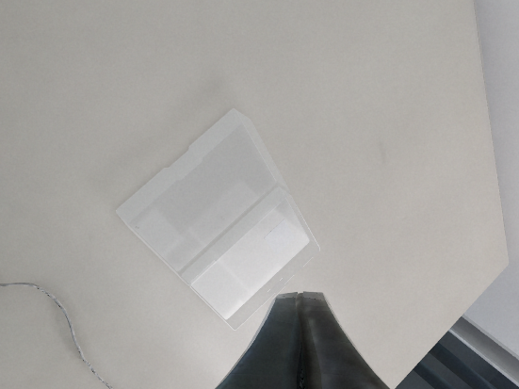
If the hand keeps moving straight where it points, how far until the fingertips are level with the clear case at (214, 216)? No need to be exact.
29 cm

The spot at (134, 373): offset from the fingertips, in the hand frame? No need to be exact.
13 cm to the left, 24 cm down and 28 cm forward

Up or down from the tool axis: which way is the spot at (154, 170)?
Down

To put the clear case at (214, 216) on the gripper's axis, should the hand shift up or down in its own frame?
Down

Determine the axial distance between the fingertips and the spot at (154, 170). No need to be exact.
26 cm

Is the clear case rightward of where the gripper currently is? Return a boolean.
False

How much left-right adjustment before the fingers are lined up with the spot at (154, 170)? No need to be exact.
9 cm to the left

